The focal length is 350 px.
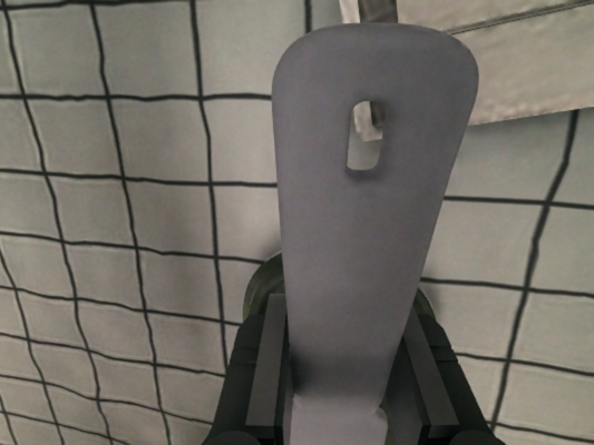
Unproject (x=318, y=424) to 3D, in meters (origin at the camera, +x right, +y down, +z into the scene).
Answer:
(0.007, 0.065, 0.112)

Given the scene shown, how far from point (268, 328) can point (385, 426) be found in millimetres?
61

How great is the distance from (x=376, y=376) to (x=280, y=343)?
0.081 feet

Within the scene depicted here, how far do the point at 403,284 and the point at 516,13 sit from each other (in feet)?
0.312

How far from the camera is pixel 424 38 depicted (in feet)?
0.117

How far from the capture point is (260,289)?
0.480ft

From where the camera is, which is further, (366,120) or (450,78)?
(366,120)

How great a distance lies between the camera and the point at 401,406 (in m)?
0.074

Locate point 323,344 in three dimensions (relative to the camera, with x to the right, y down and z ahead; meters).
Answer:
(0.006, 0.026, 0.074)

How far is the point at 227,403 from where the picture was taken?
2.74 inches

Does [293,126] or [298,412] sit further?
[298,412]

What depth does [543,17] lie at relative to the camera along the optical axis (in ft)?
0.321

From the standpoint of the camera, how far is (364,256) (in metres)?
0.056

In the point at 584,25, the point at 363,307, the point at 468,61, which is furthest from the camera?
the point at 584,25

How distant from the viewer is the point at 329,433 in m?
0.113

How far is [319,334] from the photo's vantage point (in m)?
0.072
